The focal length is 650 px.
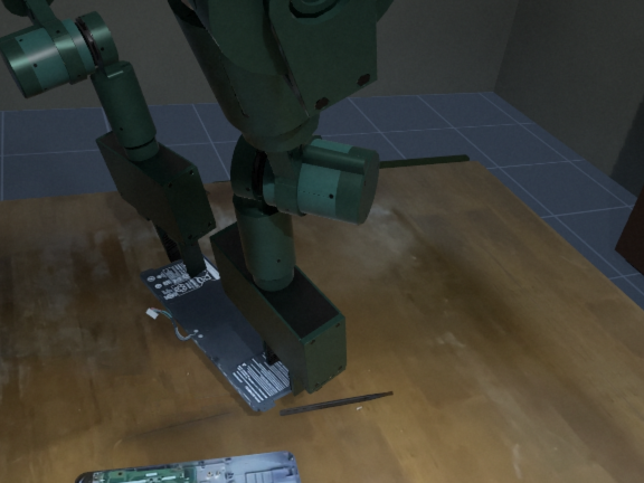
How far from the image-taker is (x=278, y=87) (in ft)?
1.077

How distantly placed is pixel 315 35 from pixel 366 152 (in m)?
0.259

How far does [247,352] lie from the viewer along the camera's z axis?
73.3 centimetres

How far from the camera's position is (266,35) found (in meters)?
0.178

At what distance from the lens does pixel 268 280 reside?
545mm

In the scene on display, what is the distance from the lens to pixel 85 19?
61.8 cm

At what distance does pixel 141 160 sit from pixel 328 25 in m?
0.569

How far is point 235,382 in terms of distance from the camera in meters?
0.697

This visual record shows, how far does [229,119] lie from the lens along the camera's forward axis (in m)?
0.364

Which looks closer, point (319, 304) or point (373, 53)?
point (373, 53)

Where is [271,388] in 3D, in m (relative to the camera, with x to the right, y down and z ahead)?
(-0.054, 0.157, 0.695)

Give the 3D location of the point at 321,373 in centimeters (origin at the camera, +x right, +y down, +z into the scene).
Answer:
(-0.1, 11.8, 58.1)

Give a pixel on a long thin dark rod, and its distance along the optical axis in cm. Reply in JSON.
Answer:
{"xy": [384, 394], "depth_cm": 78.6}

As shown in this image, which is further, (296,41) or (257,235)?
(257,235)

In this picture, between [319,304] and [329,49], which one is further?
[319,304]

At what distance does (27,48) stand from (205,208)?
234mm

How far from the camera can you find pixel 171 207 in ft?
2.272

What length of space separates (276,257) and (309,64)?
13.44 inches
